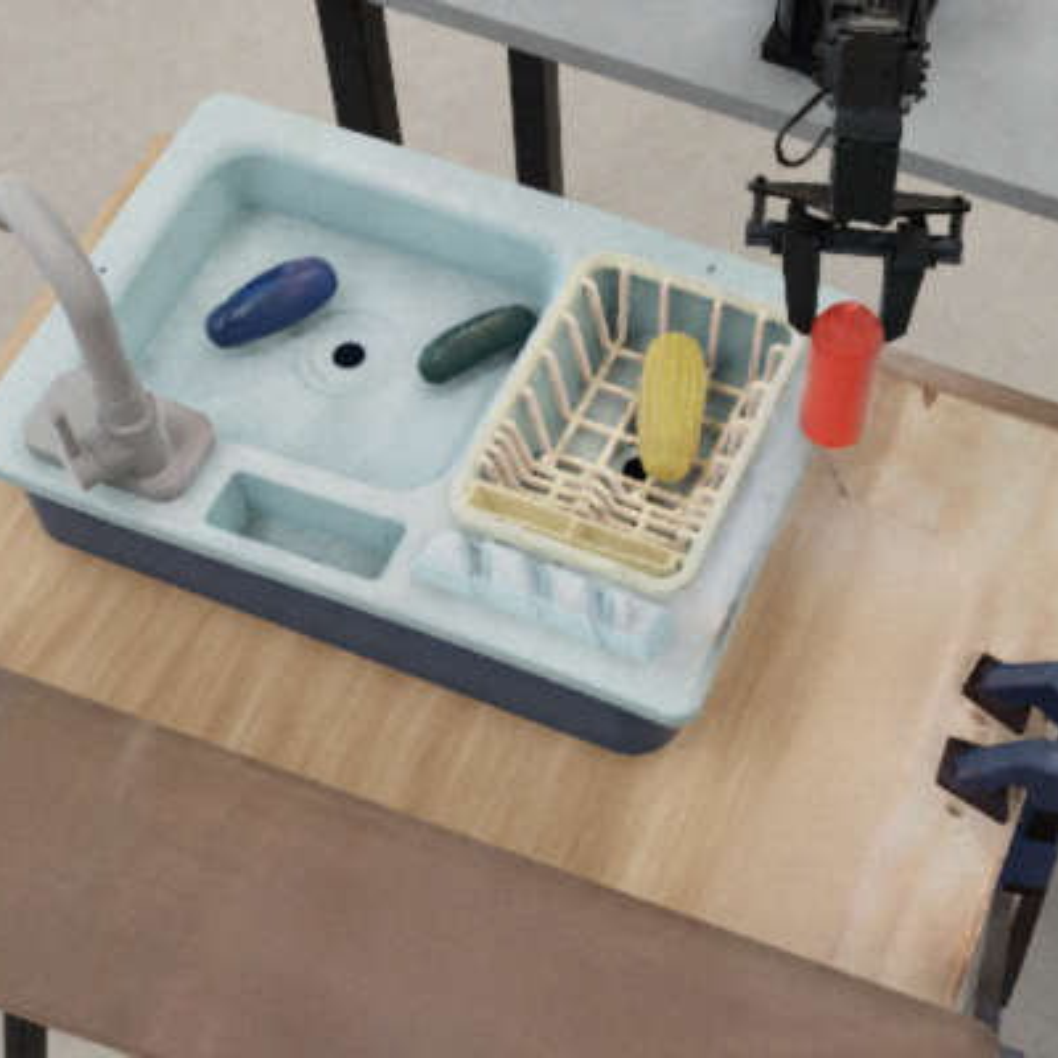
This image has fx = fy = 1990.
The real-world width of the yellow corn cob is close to 1.4 in.
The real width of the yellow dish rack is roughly 5.1 in.
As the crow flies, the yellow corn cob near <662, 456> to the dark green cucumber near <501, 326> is 4.9 in.
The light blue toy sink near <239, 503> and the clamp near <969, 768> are 15.2 in apart.
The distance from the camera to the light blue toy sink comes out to 39.1 in.
